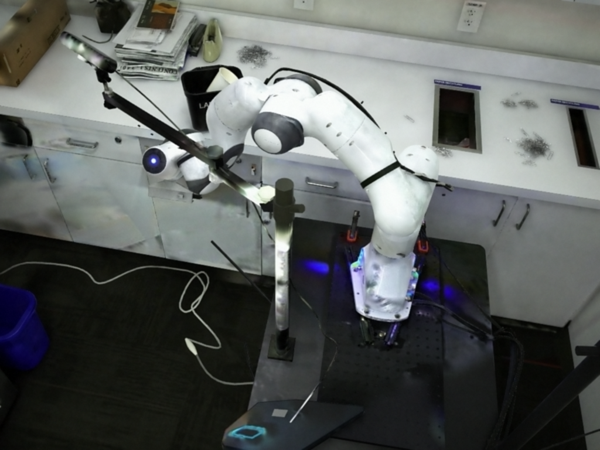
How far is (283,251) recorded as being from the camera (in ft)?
3.553

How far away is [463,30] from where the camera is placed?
2.032 meters

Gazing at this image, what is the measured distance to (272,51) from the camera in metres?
2.147

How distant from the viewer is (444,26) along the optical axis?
203.6cm

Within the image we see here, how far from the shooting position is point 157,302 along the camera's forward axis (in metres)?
2.385

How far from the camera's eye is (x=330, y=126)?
117.8 cm

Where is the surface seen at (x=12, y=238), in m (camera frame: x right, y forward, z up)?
(-1.323, 2.565, -0.061)

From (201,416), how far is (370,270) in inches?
40.90

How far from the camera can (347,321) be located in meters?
1.475

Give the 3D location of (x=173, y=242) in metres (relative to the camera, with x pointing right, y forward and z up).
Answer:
(-0.529, 2.322, -0.074)

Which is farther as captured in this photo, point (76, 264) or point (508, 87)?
point (76, 264)

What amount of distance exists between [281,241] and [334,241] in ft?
2.028

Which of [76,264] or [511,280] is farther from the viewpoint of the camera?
[76,264]

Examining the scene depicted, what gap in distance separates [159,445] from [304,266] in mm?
944

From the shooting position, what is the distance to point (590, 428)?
197.7cm

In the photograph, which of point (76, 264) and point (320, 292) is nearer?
point (320, 292)

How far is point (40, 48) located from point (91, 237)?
793mm
